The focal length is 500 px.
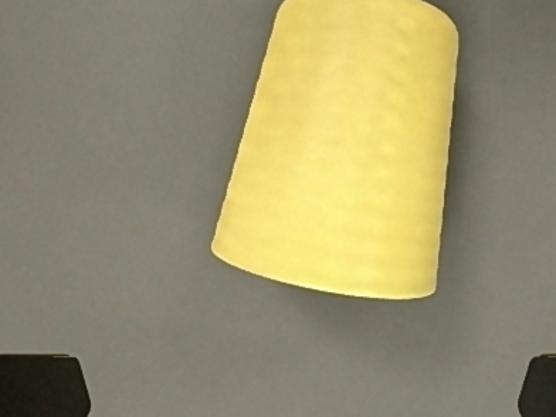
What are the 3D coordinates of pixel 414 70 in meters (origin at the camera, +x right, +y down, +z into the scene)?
(0.038, -0.037, 0.136)

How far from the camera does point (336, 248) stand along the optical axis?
0.132m

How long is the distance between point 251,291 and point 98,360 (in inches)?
3.63

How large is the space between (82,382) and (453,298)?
15.7cm

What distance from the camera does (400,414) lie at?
0.697 ft

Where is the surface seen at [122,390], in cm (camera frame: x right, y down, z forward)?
(-7.7, 9.4, 24.8)

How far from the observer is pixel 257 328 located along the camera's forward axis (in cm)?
22.3

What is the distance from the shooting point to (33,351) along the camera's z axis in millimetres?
258

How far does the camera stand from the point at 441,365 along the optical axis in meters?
0.204

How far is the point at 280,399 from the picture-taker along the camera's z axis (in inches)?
8.92

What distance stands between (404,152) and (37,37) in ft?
0.576

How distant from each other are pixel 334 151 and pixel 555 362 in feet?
0.258

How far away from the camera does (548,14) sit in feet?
0.573

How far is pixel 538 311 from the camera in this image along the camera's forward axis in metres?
0.191

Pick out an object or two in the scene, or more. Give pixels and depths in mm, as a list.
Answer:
- yellow cup (329, 151): 134 mm
